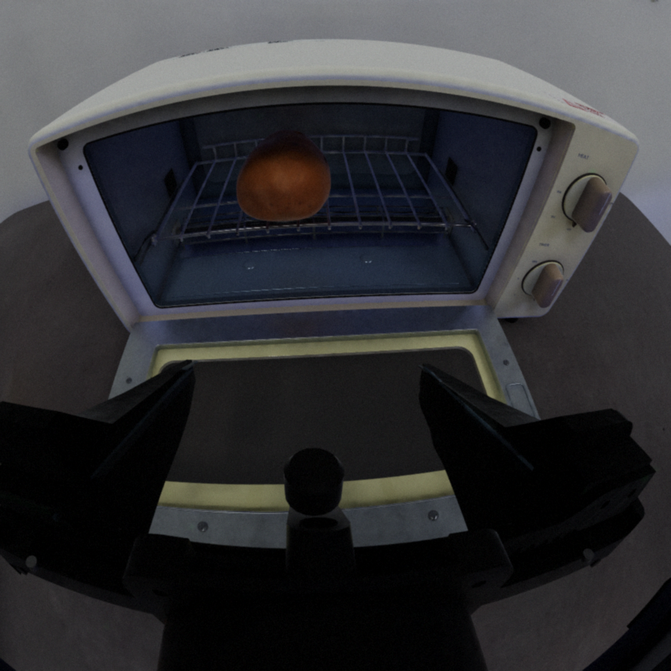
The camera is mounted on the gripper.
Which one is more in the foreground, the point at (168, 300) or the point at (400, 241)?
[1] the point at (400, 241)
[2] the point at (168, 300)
[2]

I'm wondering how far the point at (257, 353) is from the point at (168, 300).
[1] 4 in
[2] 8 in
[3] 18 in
[1]

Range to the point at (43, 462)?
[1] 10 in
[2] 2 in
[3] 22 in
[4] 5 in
[2]

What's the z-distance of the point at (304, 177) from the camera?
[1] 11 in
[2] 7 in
[2]

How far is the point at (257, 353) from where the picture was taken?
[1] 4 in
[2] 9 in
[2]

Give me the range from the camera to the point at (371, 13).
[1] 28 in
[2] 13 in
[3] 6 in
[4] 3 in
[2]

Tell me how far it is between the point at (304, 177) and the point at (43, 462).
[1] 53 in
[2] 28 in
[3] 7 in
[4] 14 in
[3]

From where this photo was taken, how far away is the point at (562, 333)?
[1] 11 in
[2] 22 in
[1]

